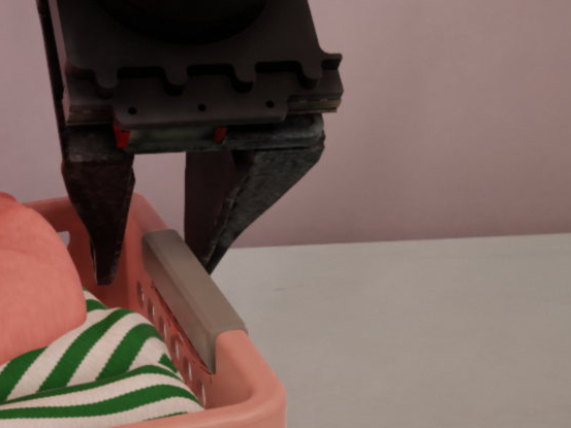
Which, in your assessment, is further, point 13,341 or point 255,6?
point 255,6

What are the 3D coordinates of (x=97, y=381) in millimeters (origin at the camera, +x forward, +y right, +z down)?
(471, -49, 43)

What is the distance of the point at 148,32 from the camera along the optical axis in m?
0.51

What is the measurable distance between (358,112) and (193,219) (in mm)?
242

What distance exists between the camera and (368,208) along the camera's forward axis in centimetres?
82.7

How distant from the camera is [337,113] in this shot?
0.81 metres

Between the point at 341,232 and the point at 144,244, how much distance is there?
0.894ft

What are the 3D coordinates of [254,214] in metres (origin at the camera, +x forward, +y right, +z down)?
(0.560, -0.010, 0.000)

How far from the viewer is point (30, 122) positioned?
0.82m

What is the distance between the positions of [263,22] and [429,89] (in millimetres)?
292

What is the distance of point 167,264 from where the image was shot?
0.54 metres

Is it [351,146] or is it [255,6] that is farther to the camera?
[351,146]

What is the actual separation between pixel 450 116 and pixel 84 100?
33.4cm

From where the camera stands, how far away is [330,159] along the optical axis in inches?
32.31

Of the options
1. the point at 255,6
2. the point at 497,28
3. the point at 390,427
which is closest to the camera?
the point at 255,6

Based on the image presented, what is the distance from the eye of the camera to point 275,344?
717 mm

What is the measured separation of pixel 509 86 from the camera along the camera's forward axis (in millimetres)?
805

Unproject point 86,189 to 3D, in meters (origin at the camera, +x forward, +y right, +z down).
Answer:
(0.527, -0.058, -0.007)

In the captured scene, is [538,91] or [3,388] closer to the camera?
[3,388]

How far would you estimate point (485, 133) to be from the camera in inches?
31.98

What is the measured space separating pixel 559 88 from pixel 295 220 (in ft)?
0.43

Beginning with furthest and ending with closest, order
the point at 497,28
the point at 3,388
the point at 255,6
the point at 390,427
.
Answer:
the point at 497,28 → the point at 390,427 → the point at 255,6 → the point at 3,388

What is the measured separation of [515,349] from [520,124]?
0.480 feet
